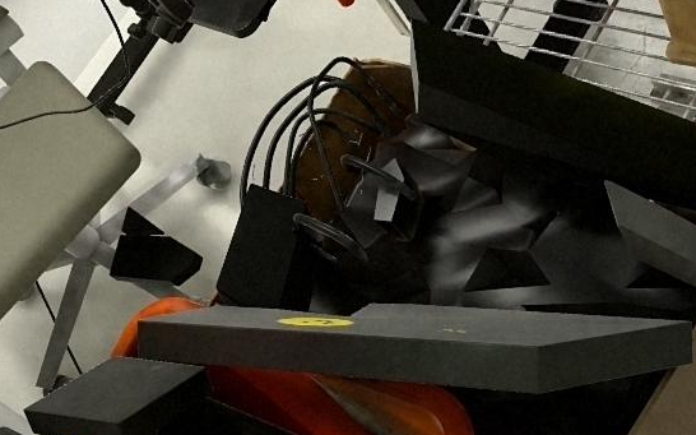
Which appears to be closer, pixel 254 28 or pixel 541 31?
pixel 541 31

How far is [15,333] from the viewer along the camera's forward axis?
2173 mm

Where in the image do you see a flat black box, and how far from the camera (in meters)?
(490, 336), 0.485 meters

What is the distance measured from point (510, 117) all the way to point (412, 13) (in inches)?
35.17

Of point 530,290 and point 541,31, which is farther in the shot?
point 541,31

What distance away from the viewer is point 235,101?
218.5 centimetres

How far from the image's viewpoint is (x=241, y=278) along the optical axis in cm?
62.8

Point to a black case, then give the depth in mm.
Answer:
[91, 401], 612 mm

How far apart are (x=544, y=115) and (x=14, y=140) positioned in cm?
144.3

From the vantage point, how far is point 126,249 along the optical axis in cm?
191.1

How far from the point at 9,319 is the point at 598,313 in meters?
1.858

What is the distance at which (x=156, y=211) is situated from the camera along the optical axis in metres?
2.143

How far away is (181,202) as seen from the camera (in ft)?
6.949

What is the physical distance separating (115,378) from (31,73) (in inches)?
54.27

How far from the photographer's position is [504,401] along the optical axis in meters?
0.595

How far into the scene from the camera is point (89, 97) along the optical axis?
2296 mm

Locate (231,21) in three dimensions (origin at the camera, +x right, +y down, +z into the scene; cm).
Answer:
(-13.0, -21.9, 109.1)

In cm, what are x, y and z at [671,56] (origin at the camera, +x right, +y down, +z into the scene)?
(27.6, -13.7, 83.9)
